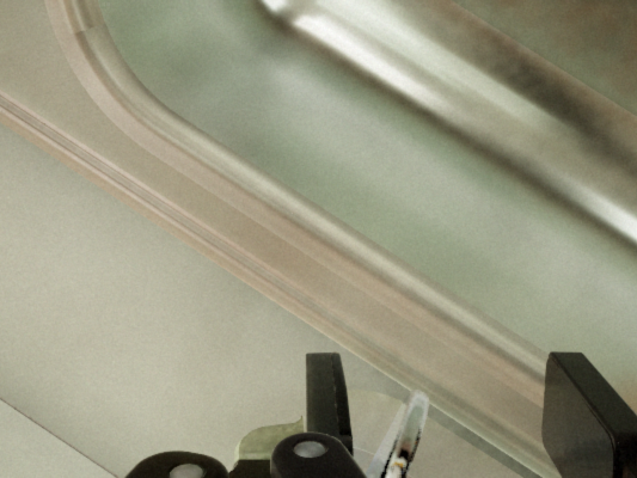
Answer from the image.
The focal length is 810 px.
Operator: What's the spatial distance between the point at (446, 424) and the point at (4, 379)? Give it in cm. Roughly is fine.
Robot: around 18cm
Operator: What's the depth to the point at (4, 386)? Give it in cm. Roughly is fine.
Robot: around 33cm
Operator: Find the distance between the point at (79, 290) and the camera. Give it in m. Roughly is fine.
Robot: around 0.29m
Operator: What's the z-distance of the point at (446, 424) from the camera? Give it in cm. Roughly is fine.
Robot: around 26cm
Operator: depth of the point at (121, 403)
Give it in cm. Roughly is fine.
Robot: around 31cm
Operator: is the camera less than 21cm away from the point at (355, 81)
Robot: no
